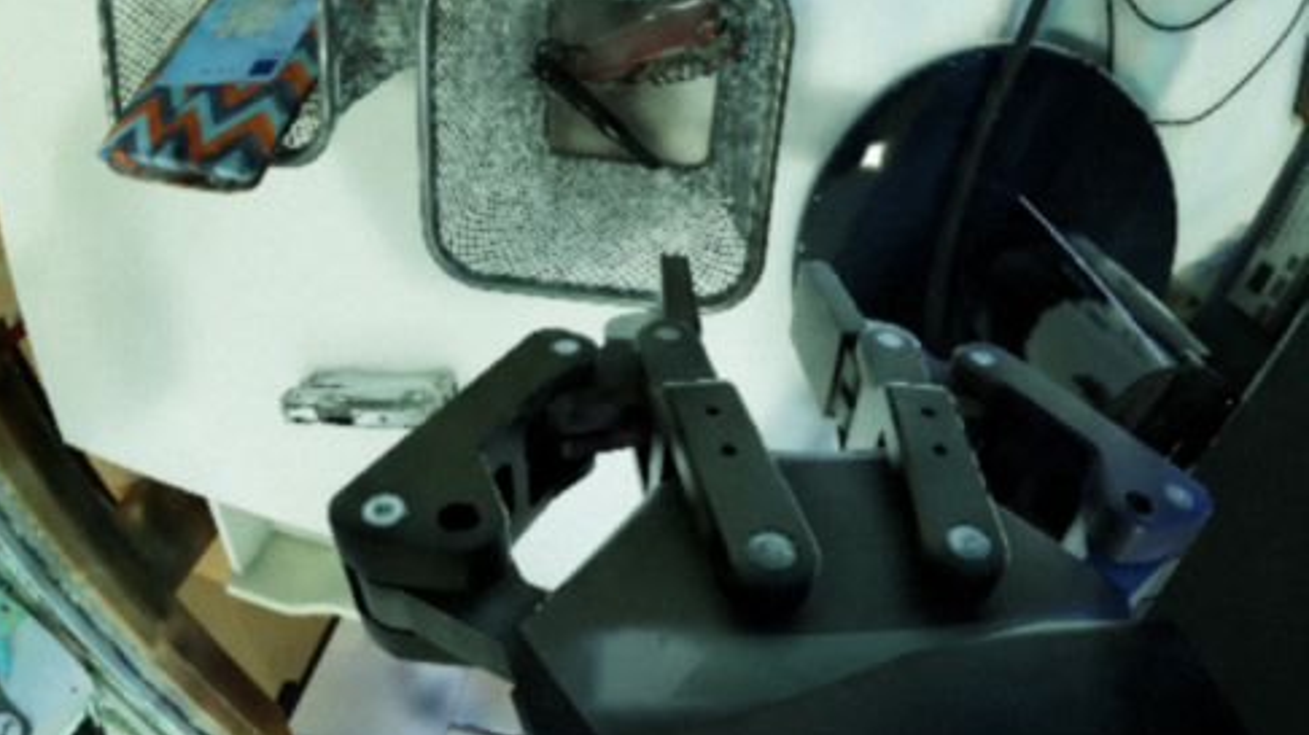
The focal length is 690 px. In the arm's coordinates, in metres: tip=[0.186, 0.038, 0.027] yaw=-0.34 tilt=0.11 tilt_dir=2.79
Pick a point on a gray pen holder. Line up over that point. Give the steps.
Gray pen holder: at (585, 4)
Where the gripper would land: (738, 271)
Gap right in the picture ~ -0.062 m
Gap up in the picture ~ 0.065 m
Picture right, in the arm's axes = (cos(yaw), sin(yaw)) = (cos(-0.34), sin(-0.34)) = (0.943, -0.333)
Picture up, in the arm's axes = (-sin(yaw), cos(yaw)) = (0.333, 0.943)
Move = gap right * picture right + gap up * picture up = -0.062 * (0.943, -0.333) + 0.065 * (0.333, 0.943) = (-0.037, 0.082) m
Target = tip + move = (0.186, 0.038) + (-0.037, 0.082) = (0.149, 0.120) m
Length of the move = sqrt((-0.037)**2 + 0.082**2) = 0.090 m
Already lined up (within 0.02 m)? 0.090 >= 0.02, so no
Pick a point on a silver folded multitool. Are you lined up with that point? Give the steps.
Silver folded multitool: at (386, 391)
Where the gripper would land: (738, 271)
Gap right in the picture ~ -0.154 m
Gap up in the picture ~ -0.117 m
Picture right, in the arm's axes = (cos(yaw), sin(yaw)) = (cos(-0.34), sin(-0.34)) = (0.943, -0.333)
Picture up, in the arm's axes = (-sin(yaw), cos(yaw)) = (0.333, 0.943)
Move = gap right * picture right + gap up * picture up = -0.154 * (0.943, -0.333) + (-0.117) * (0.333, 0.943) = (-0.184, -0.059) m
Target = tip + move = (0.186, 0.038) + (-0.184, -0.059) = (0.002, -0.021) m
Length of the move = sqrt((-0.184)**2 + (-0.059)**2) = 0.193 m
Lined up (within 0.02 m)? 0.193 >= 0.02, so no
